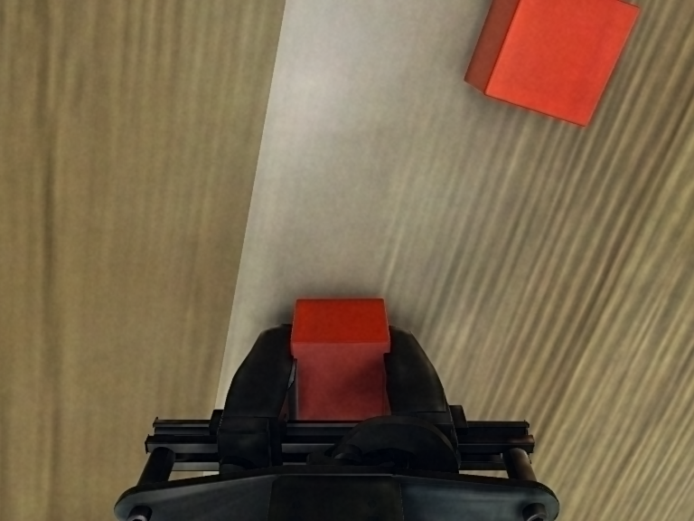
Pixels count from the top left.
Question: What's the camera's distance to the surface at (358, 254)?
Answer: 19.6 cm.

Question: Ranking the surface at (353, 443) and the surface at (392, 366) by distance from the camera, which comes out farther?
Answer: The surface at (392, 366).

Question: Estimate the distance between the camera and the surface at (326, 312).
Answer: 19.1 cm.

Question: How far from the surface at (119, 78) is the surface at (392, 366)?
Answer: 11.4 cm.

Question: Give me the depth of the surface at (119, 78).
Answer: 17.4 cm.

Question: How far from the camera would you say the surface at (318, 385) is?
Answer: 18.1 cm.

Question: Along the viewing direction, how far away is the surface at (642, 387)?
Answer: 21.8 cm.

